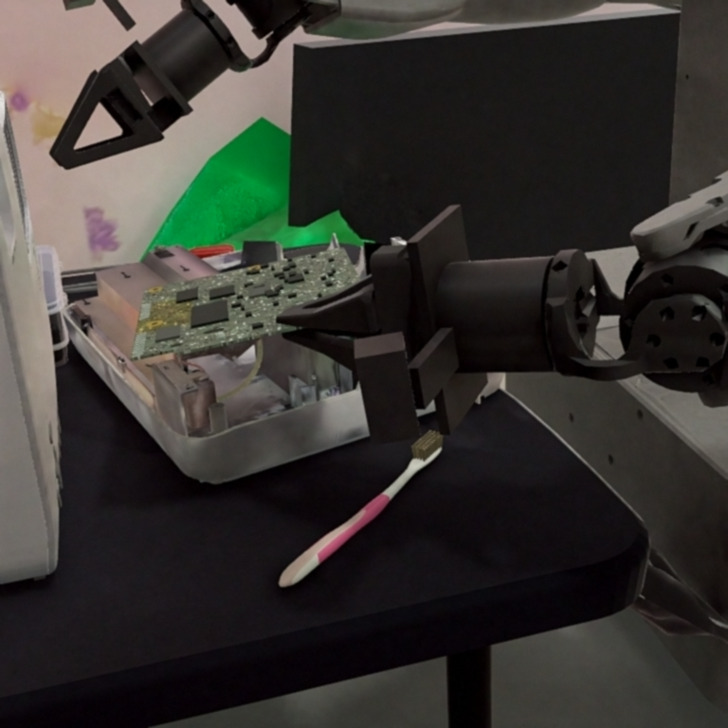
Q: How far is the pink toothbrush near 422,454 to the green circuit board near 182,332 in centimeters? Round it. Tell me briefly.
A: ~18 cm
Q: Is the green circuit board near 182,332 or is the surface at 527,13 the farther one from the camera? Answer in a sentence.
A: The surface at 527,13 is the farther one.
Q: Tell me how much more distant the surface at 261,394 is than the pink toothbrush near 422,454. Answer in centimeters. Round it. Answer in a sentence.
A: The surface at 261,394 sits 11 cm further back.
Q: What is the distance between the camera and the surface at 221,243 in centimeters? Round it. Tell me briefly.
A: Somewhere near 158 cm.
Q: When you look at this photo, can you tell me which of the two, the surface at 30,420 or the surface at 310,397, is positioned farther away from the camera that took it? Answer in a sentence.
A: The surface at 310,397, it's more distant.
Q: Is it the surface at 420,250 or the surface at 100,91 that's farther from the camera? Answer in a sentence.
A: The surface at 100,91 is further.
